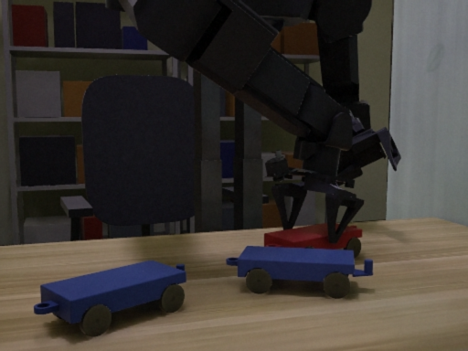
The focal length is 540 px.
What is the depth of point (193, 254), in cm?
90.0
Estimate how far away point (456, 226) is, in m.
1.118
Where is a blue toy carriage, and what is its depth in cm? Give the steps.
Location: (260, 258)
Edge pixels: (237, 269), (371, 275)
Apparent span = √((371 - 237)² + (275 - 269)²) = 134 px
True span ≈ 17.4 cm
Depth = focal length · true span / apparent span = 540 · 17.4 / 134 = 70.1 cm
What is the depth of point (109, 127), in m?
1.982
